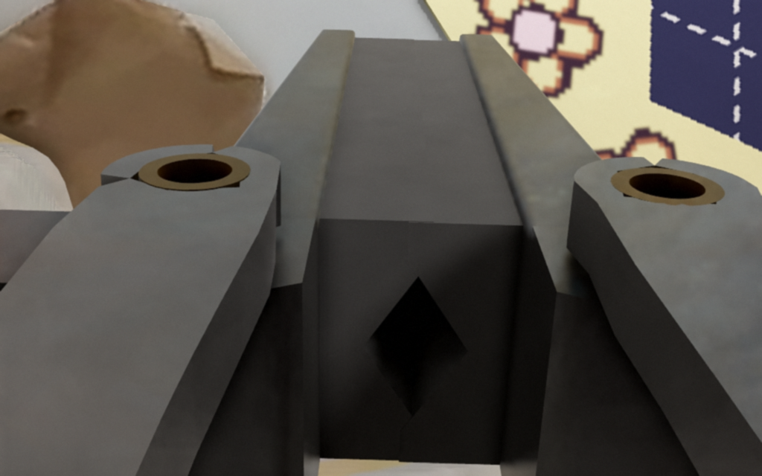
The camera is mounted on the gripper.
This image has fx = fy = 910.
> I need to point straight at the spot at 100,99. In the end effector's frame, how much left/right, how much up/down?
The sideways and vertical offset from the gripper's axis to the spot at 100,99 is 6.9 cm left and 2.2 cm down.
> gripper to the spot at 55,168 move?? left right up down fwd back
Head 7.7 cm left, 3.5 cm down and 7.9 cm forward.
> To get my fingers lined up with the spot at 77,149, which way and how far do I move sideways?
Maybe 7.4 cm left.
